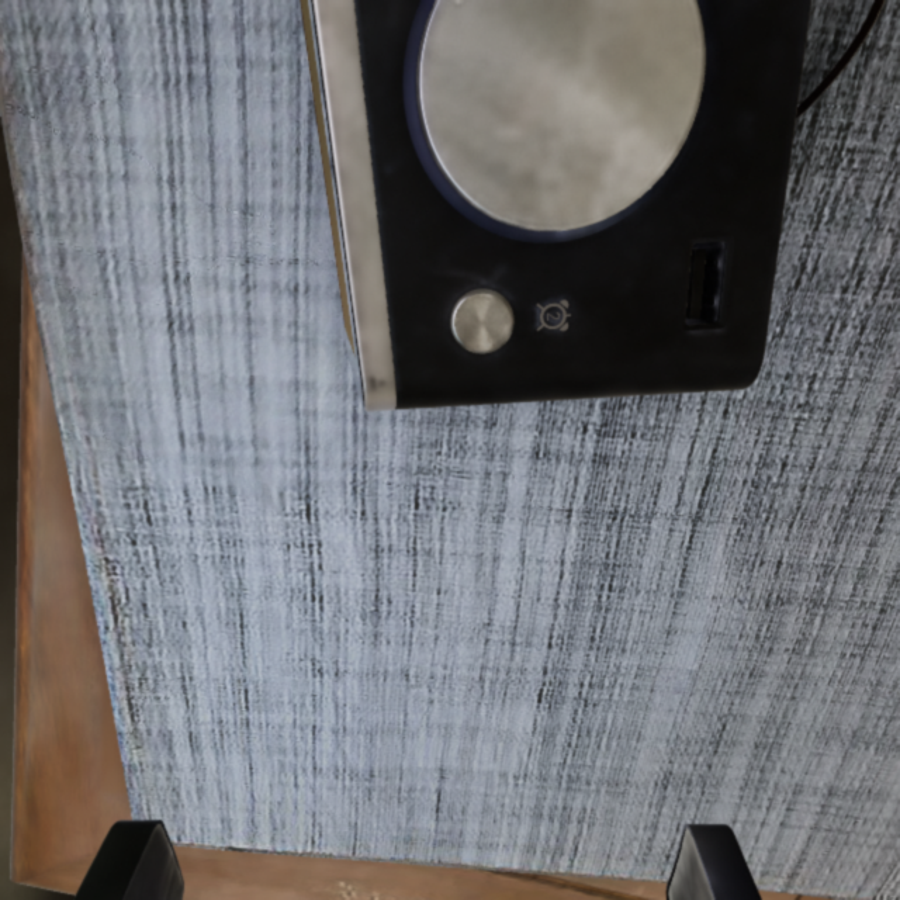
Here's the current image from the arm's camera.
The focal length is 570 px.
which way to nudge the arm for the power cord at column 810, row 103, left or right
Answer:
right
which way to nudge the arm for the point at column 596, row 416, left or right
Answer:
right
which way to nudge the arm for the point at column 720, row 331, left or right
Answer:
right
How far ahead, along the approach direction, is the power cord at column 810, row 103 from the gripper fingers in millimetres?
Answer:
79
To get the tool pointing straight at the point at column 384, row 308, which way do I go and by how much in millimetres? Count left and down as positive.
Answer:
(7, -86)
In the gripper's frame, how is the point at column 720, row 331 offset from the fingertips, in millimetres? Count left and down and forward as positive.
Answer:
(-49, -82, 21)
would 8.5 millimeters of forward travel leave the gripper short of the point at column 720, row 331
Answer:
Yes.
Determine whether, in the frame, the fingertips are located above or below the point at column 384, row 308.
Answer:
Below.
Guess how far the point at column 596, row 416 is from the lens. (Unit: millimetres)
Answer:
170
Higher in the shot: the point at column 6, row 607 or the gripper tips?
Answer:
The point at column 6, row 607.
